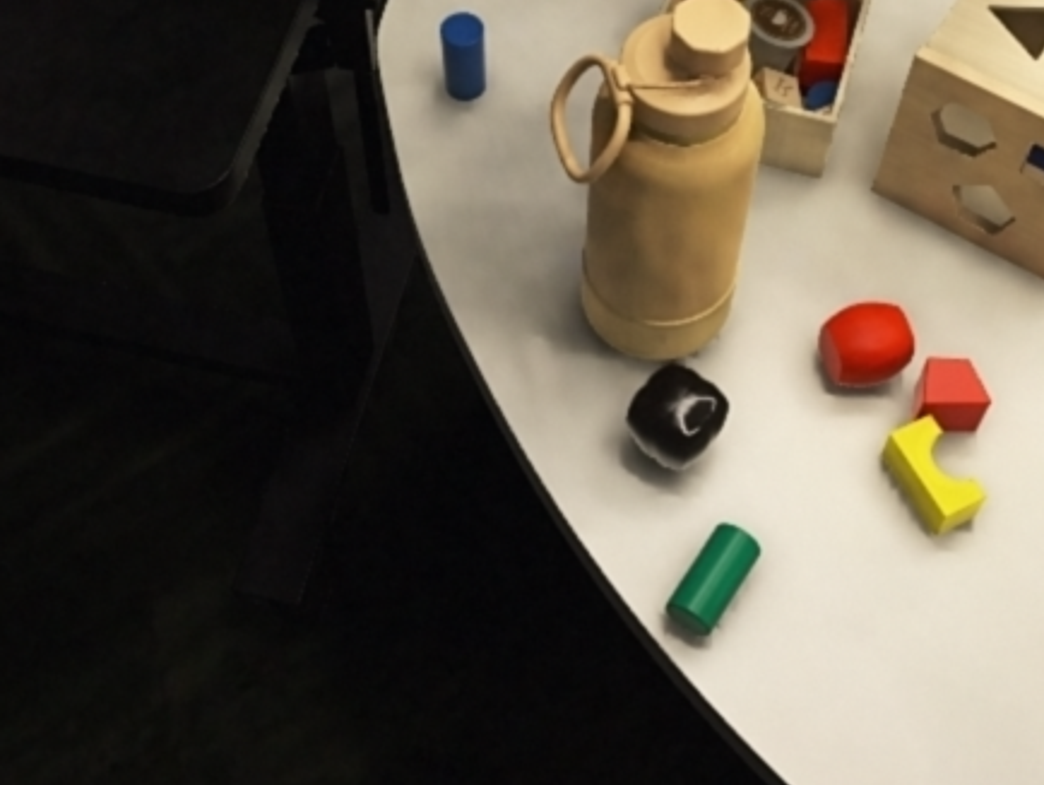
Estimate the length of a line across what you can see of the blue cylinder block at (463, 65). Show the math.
Actual size: about 6.3 cm
Endpoints: (463, 12), (463, 101)
Size in the image = 101 - 12 = 89 px
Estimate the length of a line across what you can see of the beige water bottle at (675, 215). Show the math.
Actual size: about 9.1 cm
Endpoints: (587, 199), (745, 229)
Size in the image = sqrt((745 - 587)^2 + (229 - 199)^2) = 161 px
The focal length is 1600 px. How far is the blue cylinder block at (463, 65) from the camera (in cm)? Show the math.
Distance from the camera = focal length * actual size / size in the image = 1600 * 6.3 / 89 = 113.3 cm
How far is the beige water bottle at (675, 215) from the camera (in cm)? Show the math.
Distance from the camera = focal length * actual size / size in the image = 1600 * 9.1 / 161 = 90.4 cm
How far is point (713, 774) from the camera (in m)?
1.621
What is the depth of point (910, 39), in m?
1.137
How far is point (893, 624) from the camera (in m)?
0.920
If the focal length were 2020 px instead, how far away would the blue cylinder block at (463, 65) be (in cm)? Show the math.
Distance from the camera = focal length * actual size / size in the image = 2020 * 6.3 / 89 = 143.0 cm
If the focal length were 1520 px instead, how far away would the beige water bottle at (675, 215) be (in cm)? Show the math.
Distance from the camera = focal length * actual size / size in the image = 1520 * 9.1 / 161 = 85.9 cm
